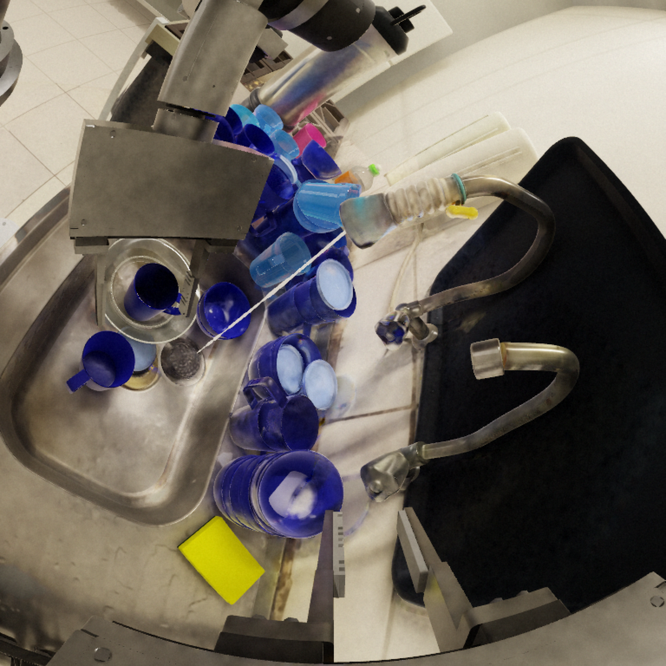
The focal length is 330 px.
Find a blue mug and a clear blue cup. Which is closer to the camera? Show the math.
Blue mug: at (298, 432), depth ≈ 46.8 cm
Clear blue cup: at (288, 244), depth ≈ 60.3 cm
Compare the depths: 46.8 < 60.3
Answer: blue mug
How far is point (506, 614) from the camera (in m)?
0.051
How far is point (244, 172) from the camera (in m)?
0.224
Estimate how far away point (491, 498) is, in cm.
25.1
